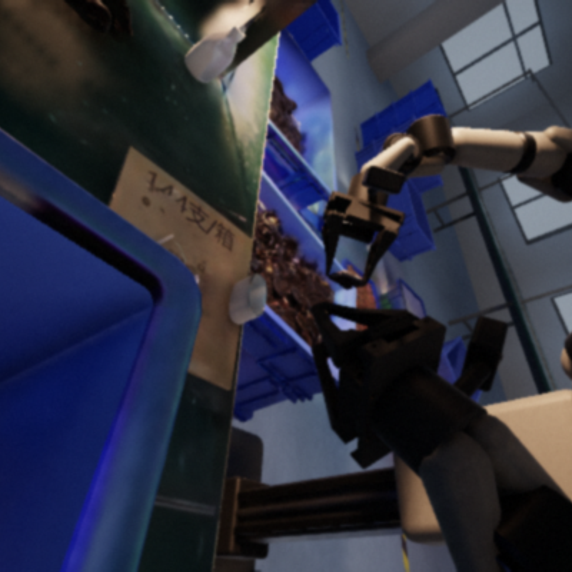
the white squeeze bottle @ (213, 47) major axis length	7 cm
the white squeeze bottle @ (213, 47) depth from viewpoint	47 cm
